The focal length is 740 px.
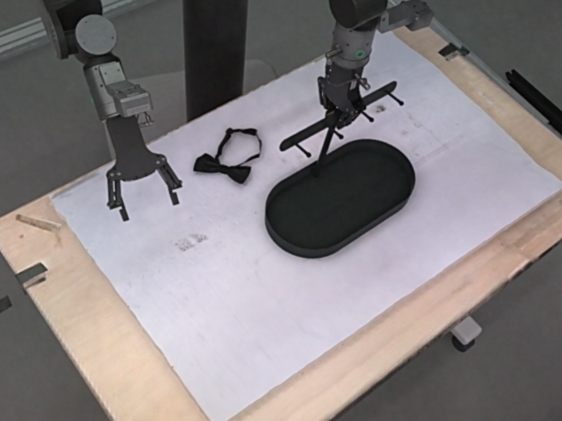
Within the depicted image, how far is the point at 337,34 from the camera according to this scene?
1024mm

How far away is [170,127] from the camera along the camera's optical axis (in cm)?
187.0

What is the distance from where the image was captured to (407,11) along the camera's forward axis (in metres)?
1.086

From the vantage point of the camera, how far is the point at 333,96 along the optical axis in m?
1.142

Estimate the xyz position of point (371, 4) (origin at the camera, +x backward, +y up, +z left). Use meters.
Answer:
(-0.947, 0.265, -0.116)

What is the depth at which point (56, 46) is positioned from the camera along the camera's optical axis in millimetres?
1061

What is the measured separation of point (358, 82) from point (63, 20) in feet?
1.472

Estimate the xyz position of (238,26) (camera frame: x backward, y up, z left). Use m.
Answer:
(-1.453, 0.363, 0.084)

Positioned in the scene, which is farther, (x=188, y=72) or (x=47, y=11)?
(x=188, y=72)

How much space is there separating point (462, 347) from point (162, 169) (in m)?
1.045

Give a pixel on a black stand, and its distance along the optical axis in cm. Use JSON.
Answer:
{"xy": [330, 190], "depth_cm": 131.8}

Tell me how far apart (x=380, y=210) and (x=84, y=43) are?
57.1 cm

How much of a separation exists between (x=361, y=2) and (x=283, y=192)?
447 millimetres

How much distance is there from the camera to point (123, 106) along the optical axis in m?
0.970

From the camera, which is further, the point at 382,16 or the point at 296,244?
the point at 296,244

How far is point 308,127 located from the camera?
114.4cm

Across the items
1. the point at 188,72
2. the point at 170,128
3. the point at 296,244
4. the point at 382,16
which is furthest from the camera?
the point at 170,128

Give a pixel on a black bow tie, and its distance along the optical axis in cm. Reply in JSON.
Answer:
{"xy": [236, 172], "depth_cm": 131.1}

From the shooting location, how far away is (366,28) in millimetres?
995
